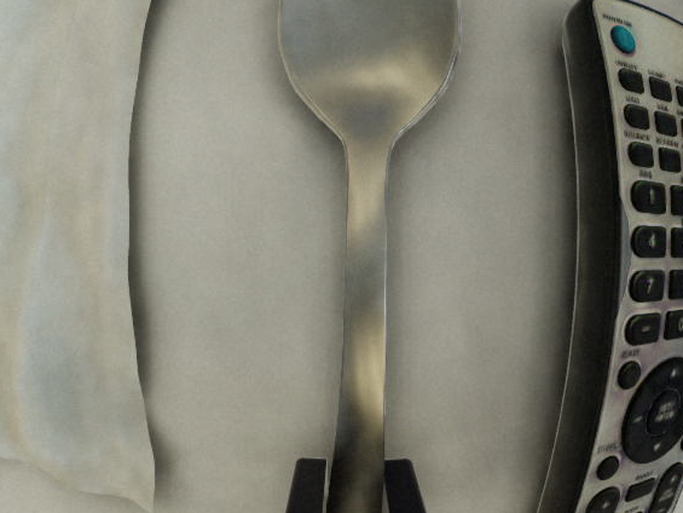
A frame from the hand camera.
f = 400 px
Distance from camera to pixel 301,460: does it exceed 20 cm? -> No
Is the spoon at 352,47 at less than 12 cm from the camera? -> Yes
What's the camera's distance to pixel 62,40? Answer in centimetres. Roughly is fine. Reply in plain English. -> In camera coordinates, pixel 62,40 has a depth of 8 cm.
